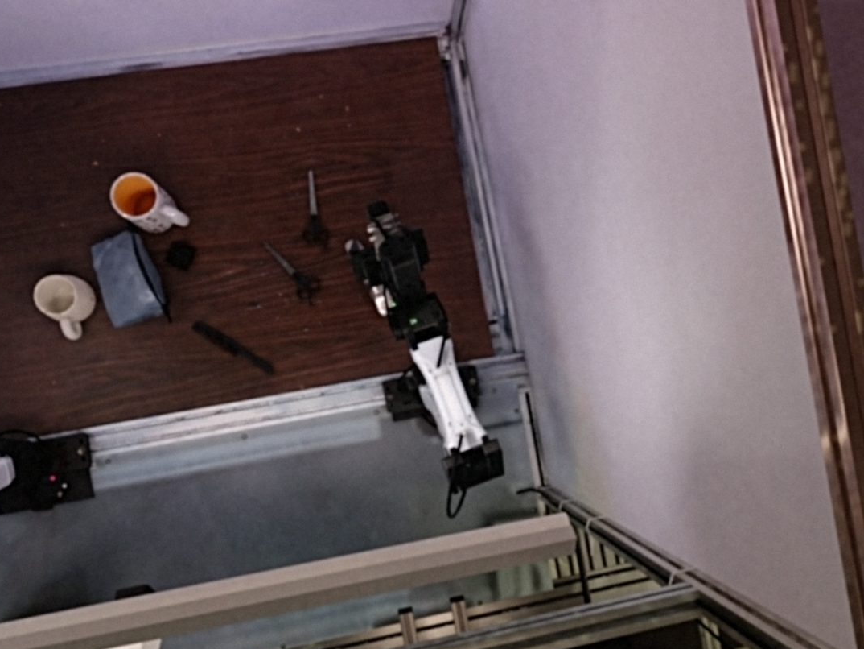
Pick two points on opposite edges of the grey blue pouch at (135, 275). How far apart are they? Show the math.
True size ≈ 11.2 cm
Edges: (101, 290), (155, 267)
Size in the image = √((155 - 101)² + (290 - 267)²) = 59 px
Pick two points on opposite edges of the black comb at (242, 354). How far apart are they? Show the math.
True size ≈ 18.6 cm
Edges: (194, 323), (271, 373)
Size in the image = √((271 - 194)² + (373 - 323)²) = 92 px
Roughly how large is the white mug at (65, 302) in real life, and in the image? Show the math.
True size ≈ 9.3 cm
Edges: (51, 317), (86, 282)
Size in the image = √((86 - 51)² + (317 - 282)²) = 49 px
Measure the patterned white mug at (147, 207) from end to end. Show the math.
True size ≈ 13.3 cm
Edges: (116, 179), (169, 227)
Size in the image = √((169 - 116)² + (227 - 179)²) = 72 px
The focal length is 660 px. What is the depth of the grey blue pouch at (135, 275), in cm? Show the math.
Depth = focal length · true size / size in the image = 660 · 11.2 / 59 = 125.3 cm
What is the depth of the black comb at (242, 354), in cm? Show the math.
Depth = focal length · true size / size in the image = 660 · 18.6 / 92 = 133.4 cm
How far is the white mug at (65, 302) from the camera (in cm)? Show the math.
Depth = focal length · true size / size in the image = 660 · 9.3 / 49 = 125.3 cm
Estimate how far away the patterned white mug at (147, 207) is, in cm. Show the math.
Depth = focal length · true size / size in the image = 660 · 13.3 / 72 = 121.9 cm
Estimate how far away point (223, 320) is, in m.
1.37
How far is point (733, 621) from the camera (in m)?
0.64
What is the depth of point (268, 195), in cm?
138.5
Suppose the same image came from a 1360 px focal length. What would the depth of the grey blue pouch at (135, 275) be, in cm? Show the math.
Depth = focal length · true size / size in the image = 1360 · 11.2 / 59 = 258.2 cm
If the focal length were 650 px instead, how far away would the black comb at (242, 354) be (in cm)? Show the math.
Depth = focal length · true size / size in the image = 650 · 18.6 / 92 = 131.4 cm
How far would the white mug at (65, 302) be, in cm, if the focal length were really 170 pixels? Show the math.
Depth = focal length · true size / size in the image = 170 · 9.3 / 49 = 32.3 cm
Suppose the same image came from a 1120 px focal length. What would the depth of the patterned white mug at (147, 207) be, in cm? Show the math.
Depth = focal length · true size / size in the image = 1120 · 13.3 / 72 = 206.9 cm
